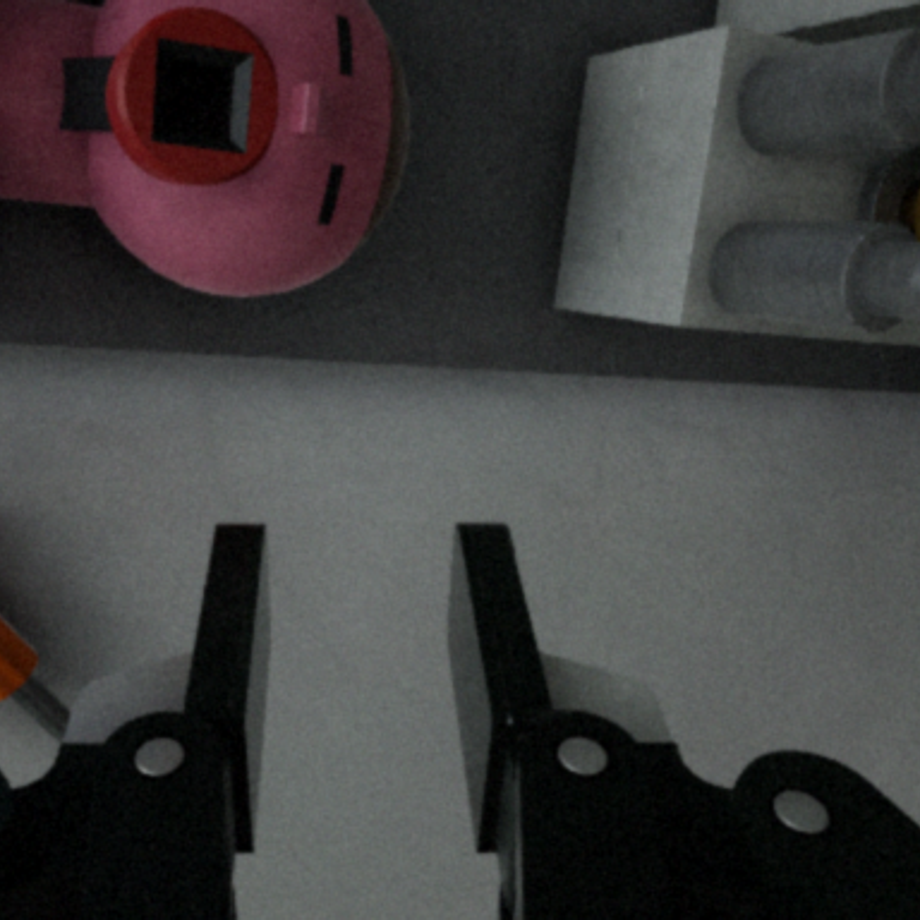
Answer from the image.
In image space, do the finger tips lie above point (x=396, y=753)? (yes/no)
yes
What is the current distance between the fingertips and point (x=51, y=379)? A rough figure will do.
roughly 4 inches
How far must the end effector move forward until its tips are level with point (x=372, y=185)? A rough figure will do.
roughly 2 inches
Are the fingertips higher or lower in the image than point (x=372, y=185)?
lower
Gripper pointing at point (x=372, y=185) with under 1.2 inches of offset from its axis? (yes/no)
no
